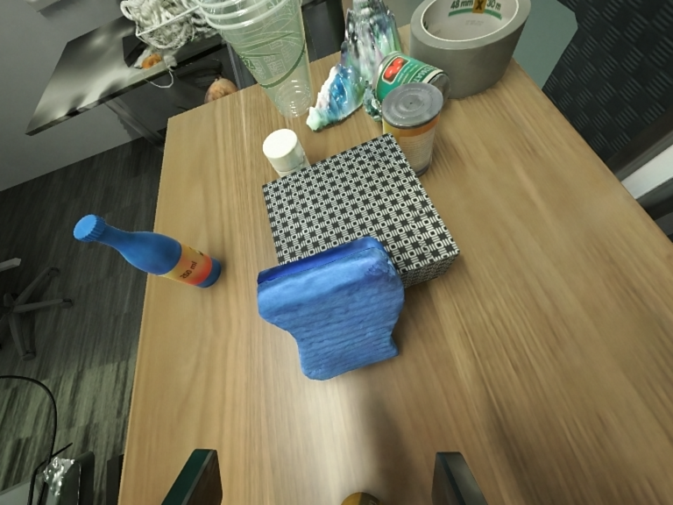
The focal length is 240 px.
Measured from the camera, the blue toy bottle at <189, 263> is 0.207m away.
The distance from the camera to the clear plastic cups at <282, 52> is 0.227m.
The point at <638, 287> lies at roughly 0.164m from the camera.
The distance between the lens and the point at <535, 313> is 0.172m.
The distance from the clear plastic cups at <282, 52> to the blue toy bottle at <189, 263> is 0.216m.
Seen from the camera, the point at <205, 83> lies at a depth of 1.180m.
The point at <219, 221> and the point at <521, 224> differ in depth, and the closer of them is the point at <521, 224>.
